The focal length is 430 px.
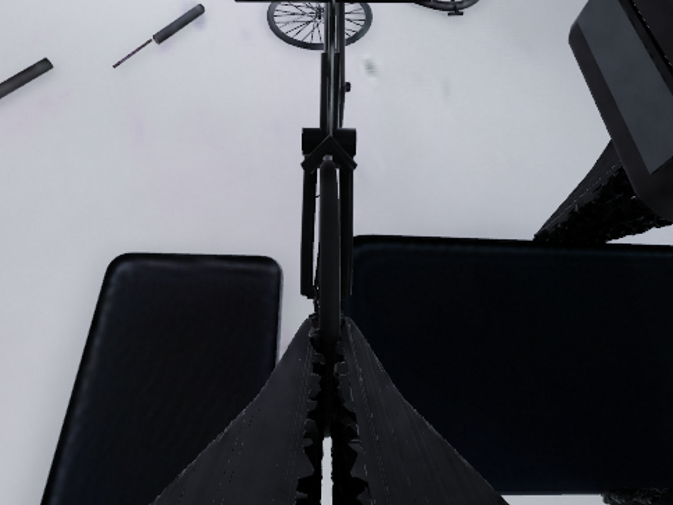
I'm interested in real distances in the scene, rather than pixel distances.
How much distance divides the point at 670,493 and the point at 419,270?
83mm

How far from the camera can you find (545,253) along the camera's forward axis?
0.517ft

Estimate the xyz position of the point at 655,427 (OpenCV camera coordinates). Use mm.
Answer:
(93, 51, 133)

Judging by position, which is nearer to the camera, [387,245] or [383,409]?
[383,409]

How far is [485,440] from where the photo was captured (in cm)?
12.5

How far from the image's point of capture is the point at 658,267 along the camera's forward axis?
161 mm

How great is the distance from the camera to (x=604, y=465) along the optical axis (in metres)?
0.126

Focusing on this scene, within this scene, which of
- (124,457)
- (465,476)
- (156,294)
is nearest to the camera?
(465,476)

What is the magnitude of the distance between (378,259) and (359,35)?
0.181 meters

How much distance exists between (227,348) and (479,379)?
91 millimetres

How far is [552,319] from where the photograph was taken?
0.478 feet

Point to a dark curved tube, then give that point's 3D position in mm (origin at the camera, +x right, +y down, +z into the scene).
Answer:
(445, 7), at (69, -159, 284)

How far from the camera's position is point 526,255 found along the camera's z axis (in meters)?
0.156

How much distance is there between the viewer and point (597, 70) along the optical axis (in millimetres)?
65

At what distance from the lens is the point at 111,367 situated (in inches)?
6.23

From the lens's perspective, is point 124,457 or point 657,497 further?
point 124,457

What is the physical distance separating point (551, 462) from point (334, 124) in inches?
4.31

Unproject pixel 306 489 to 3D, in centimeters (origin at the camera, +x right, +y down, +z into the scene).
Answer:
(-0.3, 2.5, 4.6)
